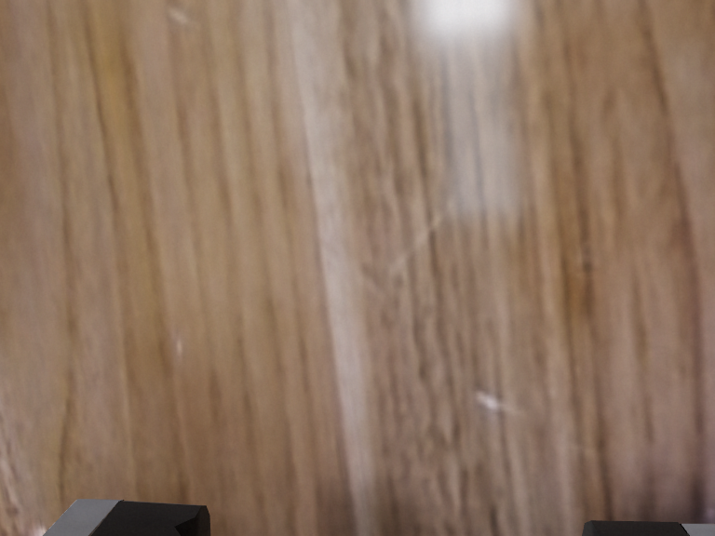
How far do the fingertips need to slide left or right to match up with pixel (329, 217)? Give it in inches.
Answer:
left: 0.5
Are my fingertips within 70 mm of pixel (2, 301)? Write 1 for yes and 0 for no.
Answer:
0
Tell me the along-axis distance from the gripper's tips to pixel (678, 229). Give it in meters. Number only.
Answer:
0.039
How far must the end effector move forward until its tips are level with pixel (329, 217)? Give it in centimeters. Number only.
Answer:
5.2
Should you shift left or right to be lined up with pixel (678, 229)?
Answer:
right
